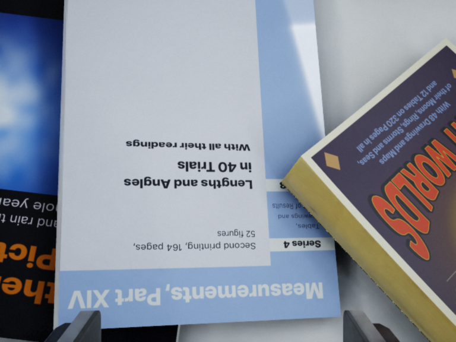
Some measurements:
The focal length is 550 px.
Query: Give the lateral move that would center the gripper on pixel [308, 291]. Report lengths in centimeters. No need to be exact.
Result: That's 4 centimeters right.
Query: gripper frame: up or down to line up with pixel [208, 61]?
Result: You'd move up.
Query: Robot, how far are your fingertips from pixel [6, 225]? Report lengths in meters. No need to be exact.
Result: 0.15 meters from the fingertips.
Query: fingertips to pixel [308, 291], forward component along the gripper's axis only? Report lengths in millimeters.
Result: Looks like 84 millimeters.
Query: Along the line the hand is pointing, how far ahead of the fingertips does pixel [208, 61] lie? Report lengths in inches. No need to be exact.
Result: 5 inches along the approach axis.
